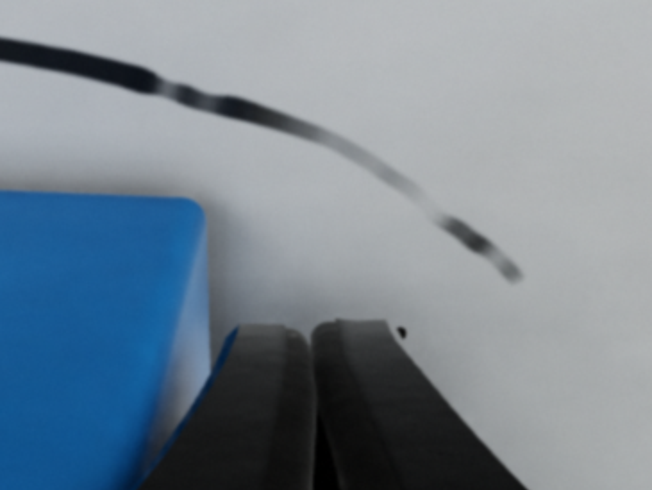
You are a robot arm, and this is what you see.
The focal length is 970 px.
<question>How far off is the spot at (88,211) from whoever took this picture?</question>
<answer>About 8.0 centimetres from the camera.</answer>
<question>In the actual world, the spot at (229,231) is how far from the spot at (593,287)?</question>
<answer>roughly 3.4 centimetres</answer>
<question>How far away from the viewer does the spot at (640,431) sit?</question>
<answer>About 9.8 centimetres.</answer>
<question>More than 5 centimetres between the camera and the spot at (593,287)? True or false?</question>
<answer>True.</answer>
